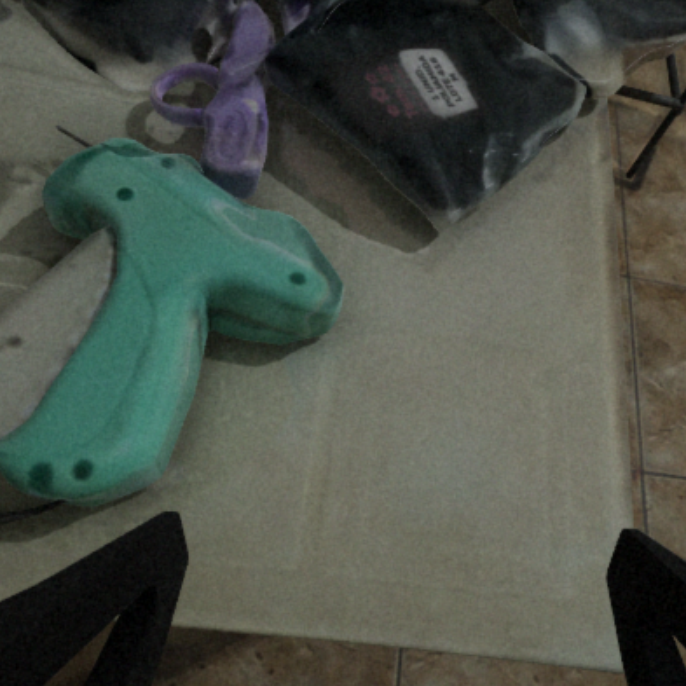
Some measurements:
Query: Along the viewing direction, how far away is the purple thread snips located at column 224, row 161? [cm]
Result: About 24.3 centimetres.
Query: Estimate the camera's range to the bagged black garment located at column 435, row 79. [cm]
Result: 27.7 centimetres, roughly.
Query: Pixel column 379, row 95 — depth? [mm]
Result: Estimated at 262 millimetres.
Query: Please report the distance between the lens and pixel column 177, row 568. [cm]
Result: I'd say 11.0 centimetres.
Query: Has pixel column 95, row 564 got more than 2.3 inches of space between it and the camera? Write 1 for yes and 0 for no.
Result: 1
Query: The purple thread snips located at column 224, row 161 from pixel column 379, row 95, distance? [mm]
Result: About 76 millimetres apart.
